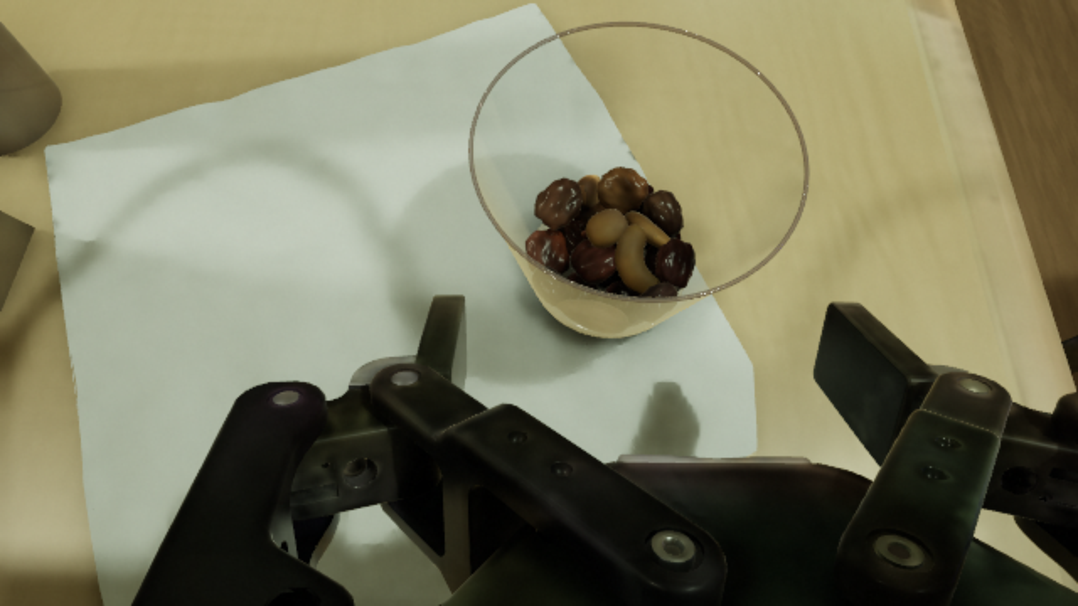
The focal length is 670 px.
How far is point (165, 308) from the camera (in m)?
0.22
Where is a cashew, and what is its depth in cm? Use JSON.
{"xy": [627, 266], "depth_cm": 21.6}
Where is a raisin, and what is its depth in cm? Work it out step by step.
Position in the image: (656, 211)
Opposite edges: (647, 195), (683, 226)
Apparent size = sqrt((683 - 647)**2 + (226 - 195)**2) = 48 px
True size ~ 1.6 cm
Depth = focal length * true size / apparent size = 670 * 1.6 / 48 = 22.3 cm
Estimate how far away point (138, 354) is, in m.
0.22
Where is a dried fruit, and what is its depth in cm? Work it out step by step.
Position in the image: (602, 263)
Opposite edges: (571, 260), (614, 260)
Apparent size = 614 - 571 = 43 px
True size ~ 1.4 cm
Depth = focal length * true size / apparent size = 670 * 1.4 / 43 = 21.8 cm
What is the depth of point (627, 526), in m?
0.08
